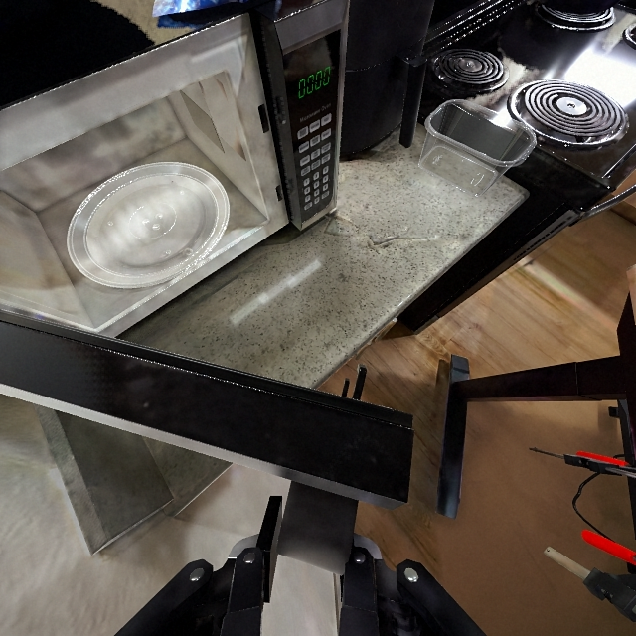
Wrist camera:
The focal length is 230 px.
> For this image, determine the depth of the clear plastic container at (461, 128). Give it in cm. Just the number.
49.9
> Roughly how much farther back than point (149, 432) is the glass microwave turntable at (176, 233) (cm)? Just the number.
30.4
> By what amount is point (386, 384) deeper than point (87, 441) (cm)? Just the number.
92.6
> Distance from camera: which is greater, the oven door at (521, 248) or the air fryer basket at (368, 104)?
oven door
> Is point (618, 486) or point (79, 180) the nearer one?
point (79, 180)
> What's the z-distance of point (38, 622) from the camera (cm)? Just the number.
16.4
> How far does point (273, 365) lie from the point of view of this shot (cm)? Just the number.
37.3
